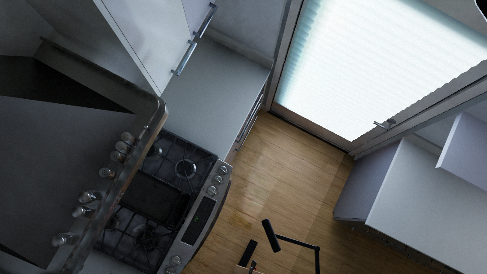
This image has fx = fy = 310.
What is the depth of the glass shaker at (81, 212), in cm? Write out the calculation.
True size ≈ 7.1 cm
Opposite edges: (71, 212), (94, 212)
Size in the image = 94 − 71 = 23 px
Distance from the camera = focal length × true size ÷ size in the image = 310 × 7.1 ÷ 23 = 95.7 cm
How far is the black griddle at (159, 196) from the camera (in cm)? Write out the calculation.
True size ≈ 22.3 cm
Opposite edges: (148, 218), (167, 182)
Size in the image = √((167 − 148)² + (218 − 182)²) = 41 px
Distance from the camera = focal length × true size ÷ size in the image = 310 × 22.3 ÷ 41 = 168.6 cm
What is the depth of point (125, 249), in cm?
182.7
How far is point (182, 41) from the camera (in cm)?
134.5
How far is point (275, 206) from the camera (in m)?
2.823
